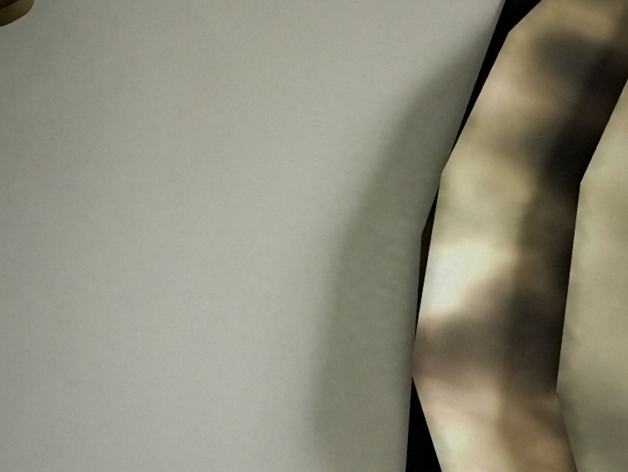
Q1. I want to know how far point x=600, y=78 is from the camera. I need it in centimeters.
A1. Roughly 36.4 centimetres.

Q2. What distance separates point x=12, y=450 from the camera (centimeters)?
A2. Roughly 34.5 centimetres.

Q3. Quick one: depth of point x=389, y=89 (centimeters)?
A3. Roughly 38.5 centimetres.

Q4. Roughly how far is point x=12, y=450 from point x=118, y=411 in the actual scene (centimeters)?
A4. Roughly 2.2 centimetres.

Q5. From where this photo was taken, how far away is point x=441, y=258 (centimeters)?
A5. Roughly 34.1 centimetres.

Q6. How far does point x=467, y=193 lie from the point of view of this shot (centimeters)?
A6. Roughly 34.9 centimetres.

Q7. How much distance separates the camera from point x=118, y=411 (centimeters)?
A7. Roughly 34.7 centimetres.

